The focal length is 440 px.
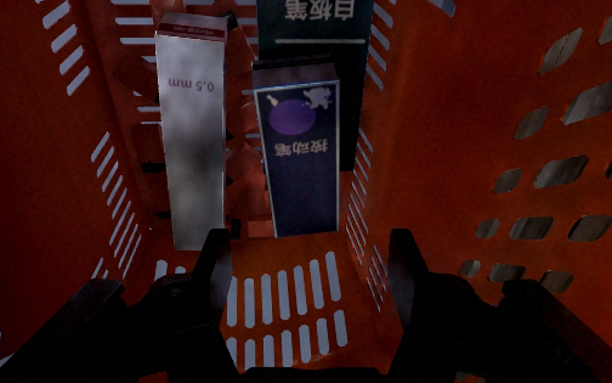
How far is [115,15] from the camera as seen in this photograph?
0.30 metres

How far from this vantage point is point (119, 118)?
0.36m

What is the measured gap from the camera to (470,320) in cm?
11.8

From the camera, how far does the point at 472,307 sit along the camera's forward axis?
0.12m

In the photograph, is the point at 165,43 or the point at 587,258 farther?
the point at 165,43

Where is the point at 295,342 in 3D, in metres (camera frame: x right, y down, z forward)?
(-0.009, 0.134, 0.392)

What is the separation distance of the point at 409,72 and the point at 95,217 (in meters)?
0.24

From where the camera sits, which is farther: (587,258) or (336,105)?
(336,105)

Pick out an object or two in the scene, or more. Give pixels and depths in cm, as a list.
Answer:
- purple pen box (304,161): 29.9 cm
- dark red block (140,68): 32.0 cm

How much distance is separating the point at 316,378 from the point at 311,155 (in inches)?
8.33

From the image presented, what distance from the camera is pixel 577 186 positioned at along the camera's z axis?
151mm

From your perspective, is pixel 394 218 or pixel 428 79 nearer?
pixel 428 79

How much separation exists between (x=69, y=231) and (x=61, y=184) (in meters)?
0.03

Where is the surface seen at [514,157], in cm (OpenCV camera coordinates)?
(8.6, -1.4, 18.2)

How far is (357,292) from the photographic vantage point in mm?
402

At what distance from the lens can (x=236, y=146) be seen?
383mm

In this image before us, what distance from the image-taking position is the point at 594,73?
138mm

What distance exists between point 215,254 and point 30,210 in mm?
170
